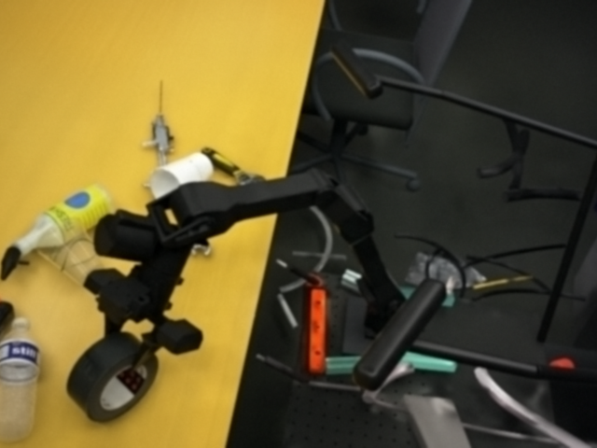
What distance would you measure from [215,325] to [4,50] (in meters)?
0.945

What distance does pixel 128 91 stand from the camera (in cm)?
169.4

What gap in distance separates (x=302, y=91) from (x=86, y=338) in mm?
836

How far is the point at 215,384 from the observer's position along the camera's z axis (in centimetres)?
116.4

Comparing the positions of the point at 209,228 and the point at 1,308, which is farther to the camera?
the point at 1,308

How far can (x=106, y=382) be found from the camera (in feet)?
3.374

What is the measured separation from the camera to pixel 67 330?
120.5cm

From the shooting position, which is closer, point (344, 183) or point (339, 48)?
point (339, 48)

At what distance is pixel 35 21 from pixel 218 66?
48.2 cm

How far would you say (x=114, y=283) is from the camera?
3.261ft

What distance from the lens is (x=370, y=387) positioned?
0.762 meters

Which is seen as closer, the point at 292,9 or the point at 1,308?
the point at 1,308

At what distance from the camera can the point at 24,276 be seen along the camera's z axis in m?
1.274

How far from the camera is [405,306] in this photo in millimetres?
833

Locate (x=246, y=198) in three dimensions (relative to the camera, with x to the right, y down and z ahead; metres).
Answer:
(-0.070, -0.035, 1.005)

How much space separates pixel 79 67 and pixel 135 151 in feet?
1.105

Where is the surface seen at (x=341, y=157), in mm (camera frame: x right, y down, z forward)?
(153, -236, 2624)

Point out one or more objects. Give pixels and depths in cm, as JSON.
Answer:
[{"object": "black tape roll", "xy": [103, 382], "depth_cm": 102.2}, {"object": "clear plastic water bottle", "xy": [17, 421], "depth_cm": 102.2}, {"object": "silver caliper", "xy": [159, 140], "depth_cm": 156.0}]
